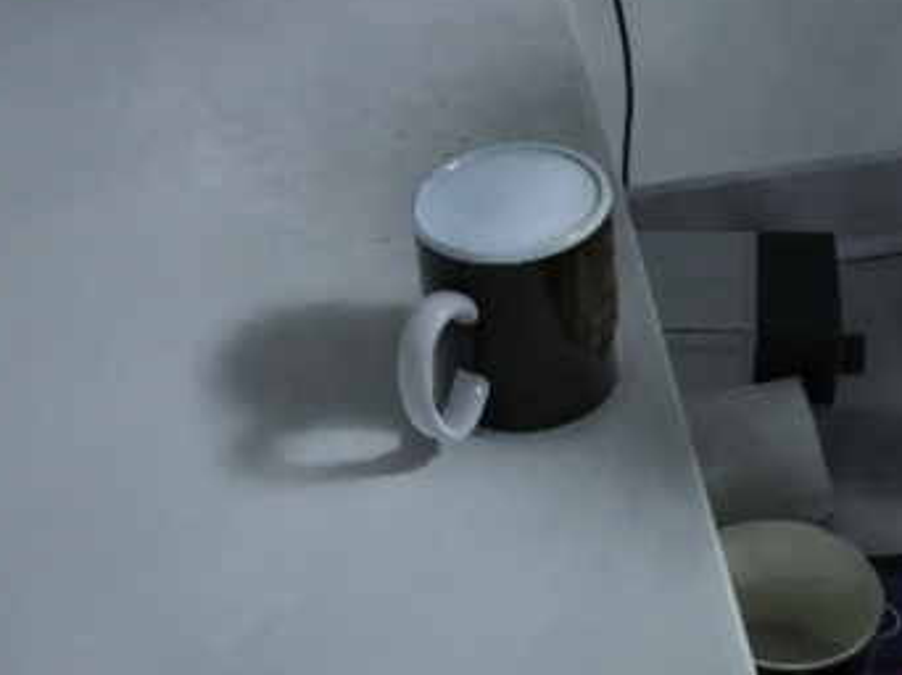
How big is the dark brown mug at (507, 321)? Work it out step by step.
Actual size ≈ 13.0 cm
Edge pixels: (497, 145), (514, 434)
Apparent size = √((514 - 497)² + (434 - 145)²) = 289 px
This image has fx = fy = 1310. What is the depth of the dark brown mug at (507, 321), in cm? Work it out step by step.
Depth = focal length × actual size / apparent size = 1310 × 13.0 / 289 = 58.9 cm
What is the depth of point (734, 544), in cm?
65.7
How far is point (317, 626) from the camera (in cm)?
53.4
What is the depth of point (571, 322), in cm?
55.0
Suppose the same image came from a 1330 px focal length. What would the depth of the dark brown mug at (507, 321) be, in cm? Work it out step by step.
Depth = focal length × actual size / apparent size = 1330 × 13.0 / 289 = 59.8 cm
